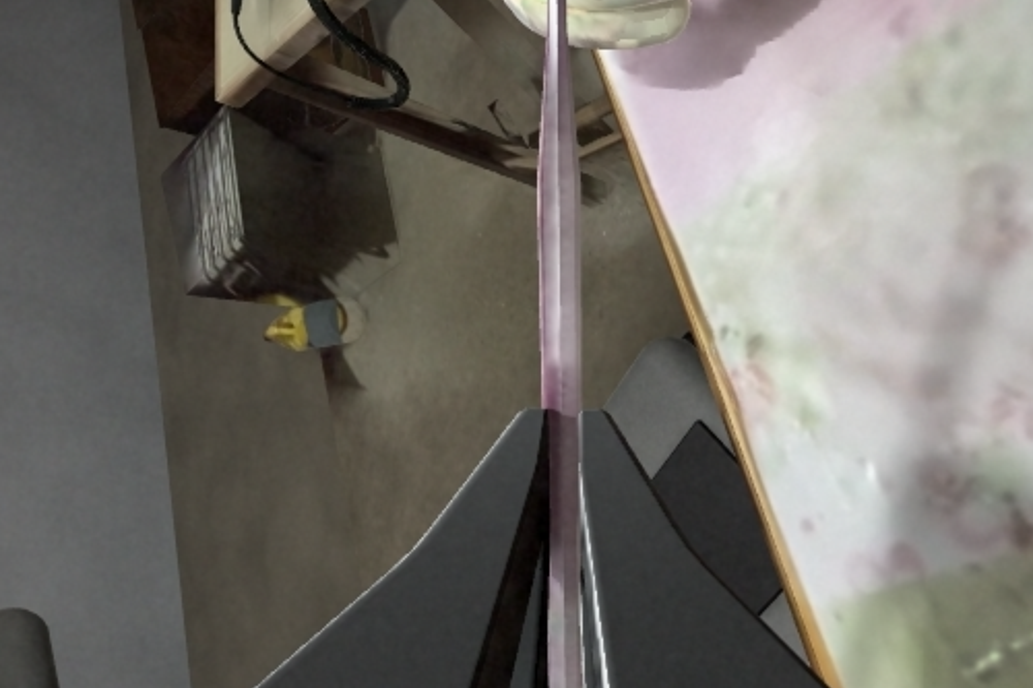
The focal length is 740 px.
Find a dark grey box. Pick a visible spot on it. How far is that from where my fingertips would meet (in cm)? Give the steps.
Where the fingertips would meet: at (565, 449), depth ≈ 8.9 cm
Dark grey box: at (224, 197), depth ≈ 147.3 cm
Ahead = object depth − fingertip depth = 147.3 − 8.9 = 138.4 cm
Right of the fingertips ≈ -71.0 cm
Down from the fingertips ≈ -34.5 cm
Straight-line distance = √(ahead² + right² + down²) = √(138.4² + (-71.0)² + (-34.5)²) = 159.3 cm
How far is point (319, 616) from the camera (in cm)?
183.5
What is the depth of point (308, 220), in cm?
152.0
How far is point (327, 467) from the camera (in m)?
1.842
